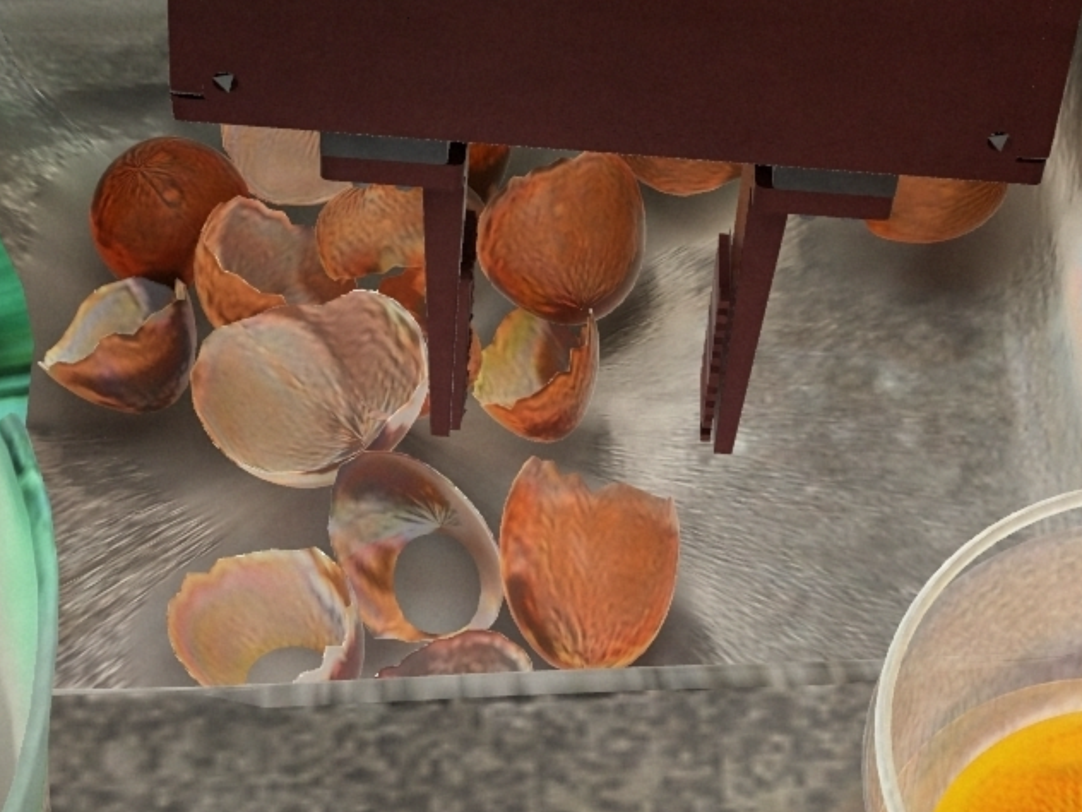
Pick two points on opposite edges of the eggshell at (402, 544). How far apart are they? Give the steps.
Real size ≈ 3.7 cm
Endpoints: (335, 557), (489, 528)
Size in the image = √((489 − 335)² + (557 − 528)²) = 157 px
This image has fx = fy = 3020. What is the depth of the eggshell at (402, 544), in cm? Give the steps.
Depth = focal length × real size / size in the image = 3020 × 3.7 / 157 = 71.2 cm
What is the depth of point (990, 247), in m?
0.811
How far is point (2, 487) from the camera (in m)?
0.450
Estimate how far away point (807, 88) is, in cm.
54.8
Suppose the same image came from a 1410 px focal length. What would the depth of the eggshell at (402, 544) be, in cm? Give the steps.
Depth = focal length × real size / size in the image = 1410 × 3.7 / 157 = 33.2 cm
